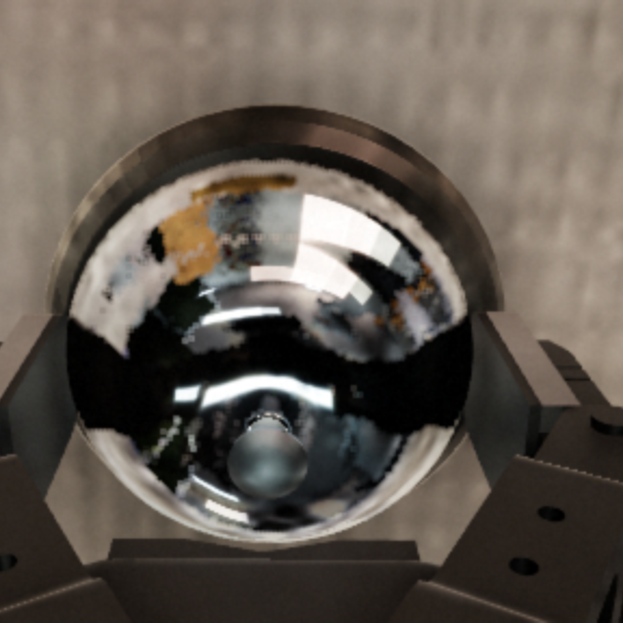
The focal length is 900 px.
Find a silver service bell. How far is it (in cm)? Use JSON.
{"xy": [280, 273], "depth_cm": 12.7}
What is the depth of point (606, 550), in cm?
7.8
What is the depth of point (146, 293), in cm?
13.2
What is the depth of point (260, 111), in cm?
14.7
